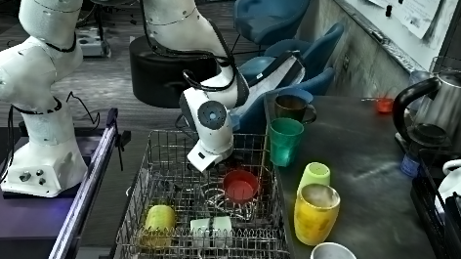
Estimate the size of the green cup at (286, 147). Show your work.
Real span ≈ 13.1 cm
Edges: (286, 118), (286, 166)
Span in pixels = 166 − 118 = 48 px
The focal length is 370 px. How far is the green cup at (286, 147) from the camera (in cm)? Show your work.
Distance = focal length × real span / span in pixels = 370 × 13.1 / 48 = 101.0 cm
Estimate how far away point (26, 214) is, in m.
0.970
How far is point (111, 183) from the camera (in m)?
2.211
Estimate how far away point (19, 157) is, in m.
0.978
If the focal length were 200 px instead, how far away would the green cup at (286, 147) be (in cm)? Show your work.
Distance = focal length × real span / span in pixels = 200 × 13.1 / 48 = 54.6 cm
